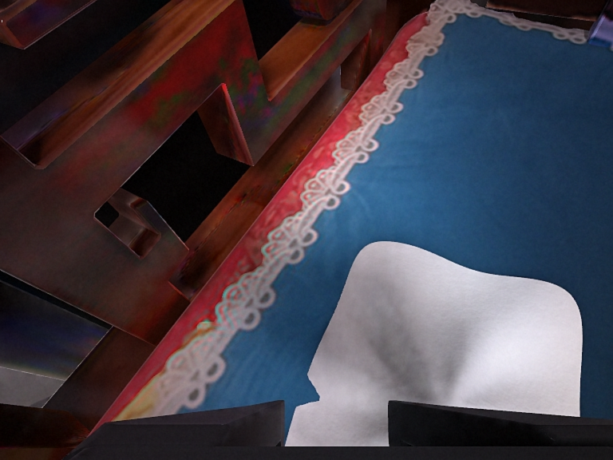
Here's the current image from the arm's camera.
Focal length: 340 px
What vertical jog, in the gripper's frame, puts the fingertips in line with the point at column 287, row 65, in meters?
up 0.185 meters
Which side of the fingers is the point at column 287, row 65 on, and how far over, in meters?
left 0.023 meters
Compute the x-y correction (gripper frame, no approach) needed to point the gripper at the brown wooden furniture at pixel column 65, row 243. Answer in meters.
left 0.109 meters and up 0.060 meters
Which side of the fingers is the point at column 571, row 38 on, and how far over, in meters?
right 0.241 meters
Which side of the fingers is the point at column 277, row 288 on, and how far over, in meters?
left 0.029 meters
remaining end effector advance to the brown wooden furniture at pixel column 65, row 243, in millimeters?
about 23 millimeters
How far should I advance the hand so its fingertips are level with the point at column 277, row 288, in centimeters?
about 10.2 centimeters
